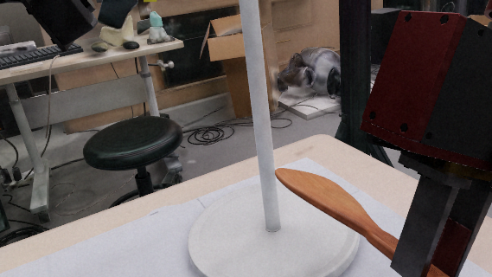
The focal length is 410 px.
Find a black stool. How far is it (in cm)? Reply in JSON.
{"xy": [120, 138], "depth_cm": 130.8}
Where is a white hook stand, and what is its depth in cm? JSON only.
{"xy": [253, 245], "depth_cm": 47.7}
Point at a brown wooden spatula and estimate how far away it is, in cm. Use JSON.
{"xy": [342, 207], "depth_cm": 35.5}
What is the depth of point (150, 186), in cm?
140.9
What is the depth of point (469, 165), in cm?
23.8
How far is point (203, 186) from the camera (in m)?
0.669
